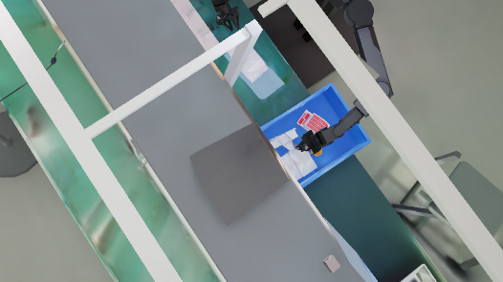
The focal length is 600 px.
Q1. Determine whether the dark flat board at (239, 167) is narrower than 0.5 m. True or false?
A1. true

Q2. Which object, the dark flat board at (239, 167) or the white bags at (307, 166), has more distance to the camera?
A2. the white bags

